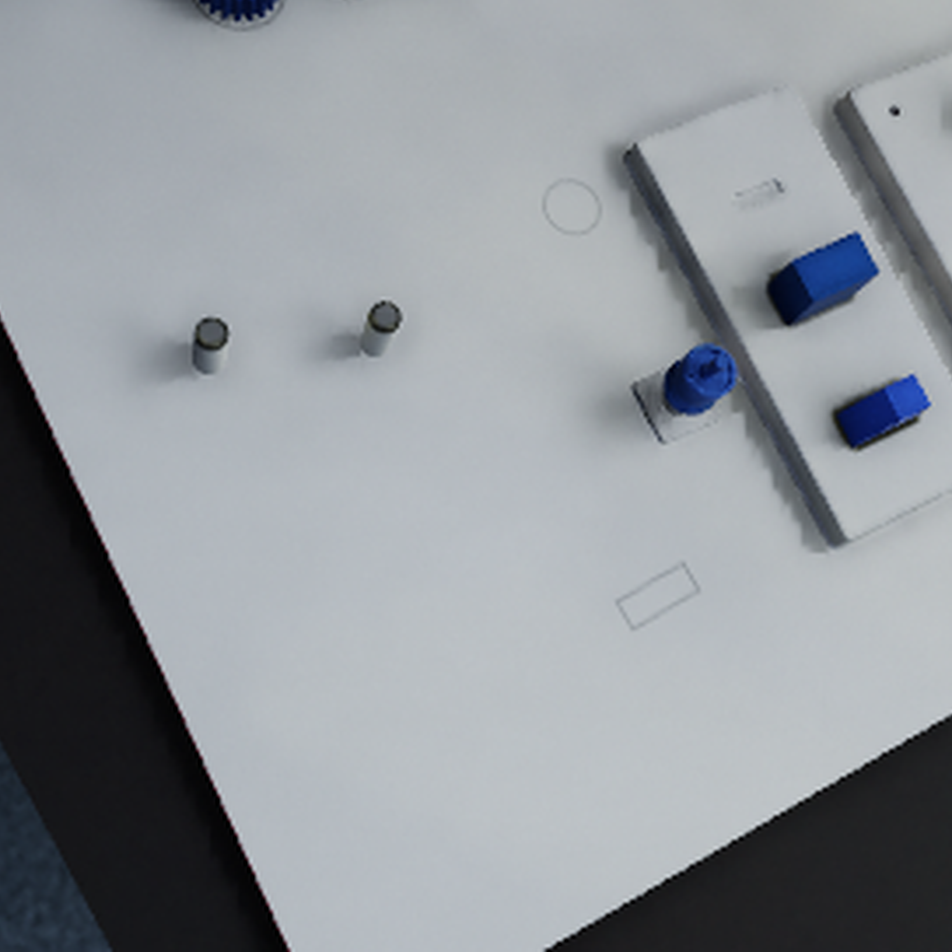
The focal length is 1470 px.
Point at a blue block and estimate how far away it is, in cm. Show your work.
Position in the image: (831, 264)
Opposite edges: (774, 302), (871, 253)
Span in pixels = √((871 − 774)² + (302 − 253)²) = 109 px
Actual span ≈ 2.7 cm
Distance from the camera = focal length × actual span / span in pixels = 1470 × 2.7 / 109 = 36.4 cm
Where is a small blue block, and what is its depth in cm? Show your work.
Position in the image: (852, 418)
Opposite edges: (844, 430), (923, 390)
Span in pixels = √((923 − 844)² + (430 − 390)²) = 89 px
Actual span ≈ 2.2 cm
Distance from the camera = focal length × actual span / span in pixels = 1470 × 2.2 / 89 = 36.3 cm
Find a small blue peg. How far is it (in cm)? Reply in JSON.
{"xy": [705, 379], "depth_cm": 34.9}
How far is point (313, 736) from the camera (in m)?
0.327
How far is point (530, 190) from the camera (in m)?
0.378
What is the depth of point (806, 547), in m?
0.370
